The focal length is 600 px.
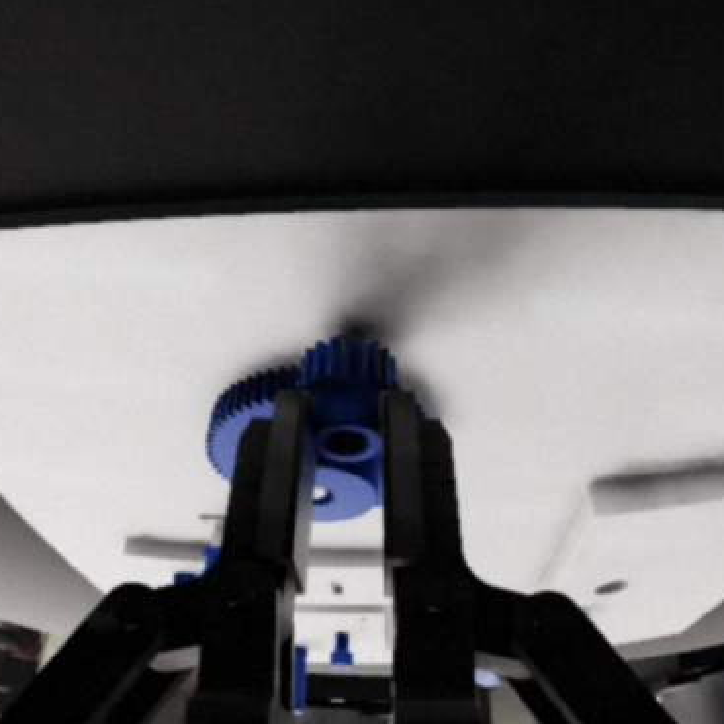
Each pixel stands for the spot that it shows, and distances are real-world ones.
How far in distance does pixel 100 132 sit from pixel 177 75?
0.071ft

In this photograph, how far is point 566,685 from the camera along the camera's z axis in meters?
0.081

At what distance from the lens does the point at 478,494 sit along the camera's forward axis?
7.87 inches

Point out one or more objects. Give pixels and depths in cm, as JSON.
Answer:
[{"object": "small blue gear", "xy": [333, 382], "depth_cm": 12.6}]

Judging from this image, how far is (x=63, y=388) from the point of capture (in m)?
0.162

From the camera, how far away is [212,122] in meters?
0.106

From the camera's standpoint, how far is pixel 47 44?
0.092 m

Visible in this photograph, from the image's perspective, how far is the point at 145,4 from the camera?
0.088 m

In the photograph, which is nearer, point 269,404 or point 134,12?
point 134,12

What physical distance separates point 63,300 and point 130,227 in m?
0.032

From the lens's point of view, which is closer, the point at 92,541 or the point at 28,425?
the point at 28,425

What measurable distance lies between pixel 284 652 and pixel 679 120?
0.128m

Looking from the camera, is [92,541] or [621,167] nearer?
[621,167]

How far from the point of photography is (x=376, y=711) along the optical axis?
597 mm

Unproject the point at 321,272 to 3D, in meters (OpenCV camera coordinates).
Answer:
(-0.009, -0.019, 0.127)

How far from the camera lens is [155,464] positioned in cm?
19.1

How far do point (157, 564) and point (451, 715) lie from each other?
196 millimetres

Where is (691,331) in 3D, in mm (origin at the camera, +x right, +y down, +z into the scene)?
(84, -6, 139)
